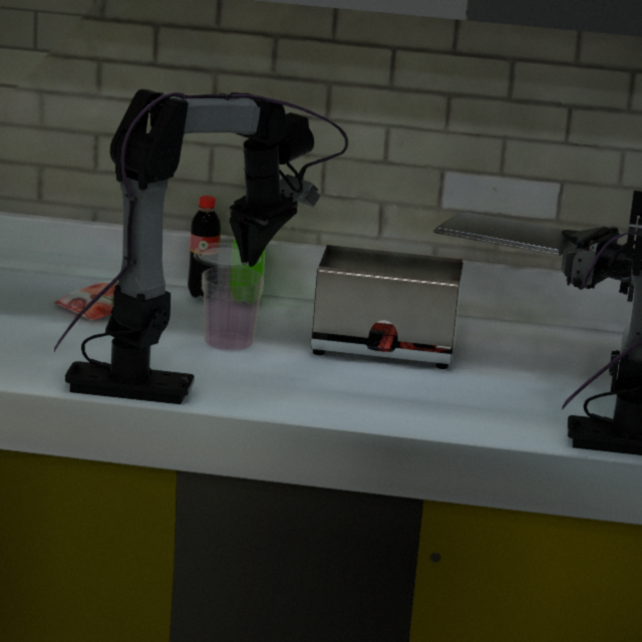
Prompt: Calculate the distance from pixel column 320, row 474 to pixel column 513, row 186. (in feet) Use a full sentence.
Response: Measured in 3D, the distance from pixel column 320, row 474 to pixel column 513, row 186 is 2.4 feet.

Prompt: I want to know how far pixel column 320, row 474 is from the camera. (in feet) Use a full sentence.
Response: The picture puts pixel column 320, row 474 at a depth of 10.3 feet.

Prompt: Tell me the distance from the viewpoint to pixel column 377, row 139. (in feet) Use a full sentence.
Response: The picture puts pixel column 377, row 139 at a depth of 11.7 feet.

